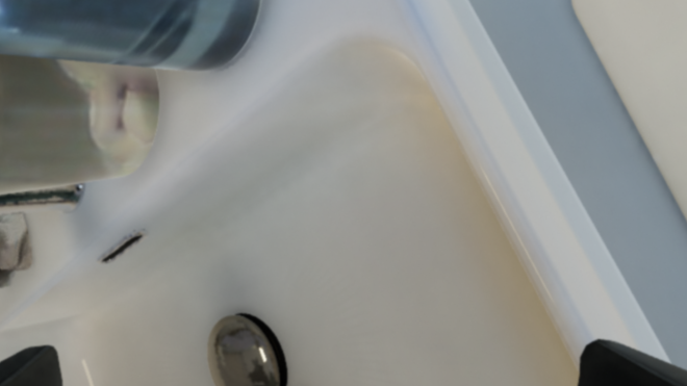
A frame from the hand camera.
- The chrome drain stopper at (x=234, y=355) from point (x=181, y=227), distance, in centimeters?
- 9.2 centimeters.
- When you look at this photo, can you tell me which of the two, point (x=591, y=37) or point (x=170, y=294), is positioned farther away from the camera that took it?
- Point (x=170, y=294).
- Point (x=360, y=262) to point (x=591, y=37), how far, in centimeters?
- 15.5 centimeters.
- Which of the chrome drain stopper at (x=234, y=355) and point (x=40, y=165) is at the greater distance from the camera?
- The chrome drain stopper at (x=234, y=355).
